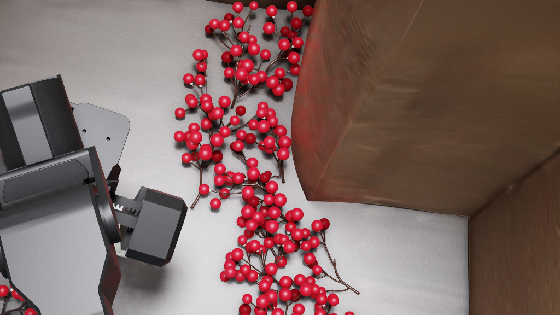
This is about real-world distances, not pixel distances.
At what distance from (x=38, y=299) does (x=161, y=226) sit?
8.28 inches

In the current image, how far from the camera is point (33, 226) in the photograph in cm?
46.7

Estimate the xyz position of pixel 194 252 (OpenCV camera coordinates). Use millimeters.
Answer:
(-99, 111, 895)

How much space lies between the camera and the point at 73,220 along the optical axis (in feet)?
1.54

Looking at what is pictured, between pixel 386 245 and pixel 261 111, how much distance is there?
219 mm

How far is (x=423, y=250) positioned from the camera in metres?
0.92

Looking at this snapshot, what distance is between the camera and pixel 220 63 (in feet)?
3.18

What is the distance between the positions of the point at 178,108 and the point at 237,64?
90 mm

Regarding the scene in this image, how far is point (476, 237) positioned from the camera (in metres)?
0.89

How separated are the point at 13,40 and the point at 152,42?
171 mm

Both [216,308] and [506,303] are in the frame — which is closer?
[506,303]

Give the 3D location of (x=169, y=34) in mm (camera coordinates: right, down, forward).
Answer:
(-140, -157, 976)

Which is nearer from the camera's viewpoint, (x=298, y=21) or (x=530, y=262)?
(x=530, y=262)

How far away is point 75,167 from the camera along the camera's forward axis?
51.7 centimetres

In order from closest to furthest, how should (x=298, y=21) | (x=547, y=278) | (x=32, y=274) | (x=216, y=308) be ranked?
(x=32, y=274) < (x=547, y=278) < (x=216, y=308) < (x=298, y=21)

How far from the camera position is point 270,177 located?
3.051 feet

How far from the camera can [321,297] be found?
85.4 cm

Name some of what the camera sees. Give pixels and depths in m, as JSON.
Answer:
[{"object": "berry spray", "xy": [264, 299], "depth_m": 0.831}]
